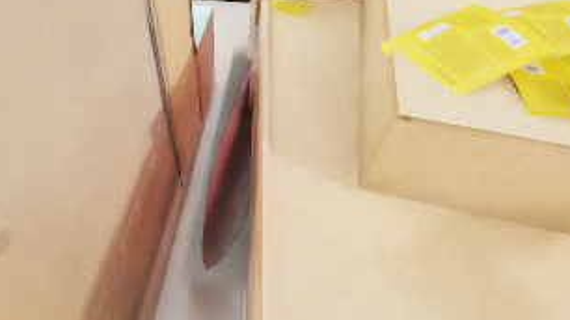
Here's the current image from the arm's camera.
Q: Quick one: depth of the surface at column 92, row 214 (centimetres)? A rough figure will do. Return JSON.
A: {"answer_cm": 55}
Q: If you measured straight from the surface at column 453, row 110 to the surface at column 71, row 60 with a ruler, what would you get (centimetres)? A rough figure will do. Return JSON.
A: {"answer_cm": 54}
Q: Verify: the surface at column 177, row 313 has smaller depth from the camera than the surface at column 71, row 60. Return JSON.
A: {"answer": false}
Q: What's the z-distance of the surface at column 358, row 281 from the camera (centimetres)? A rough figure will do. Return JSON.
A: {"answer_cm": 50}
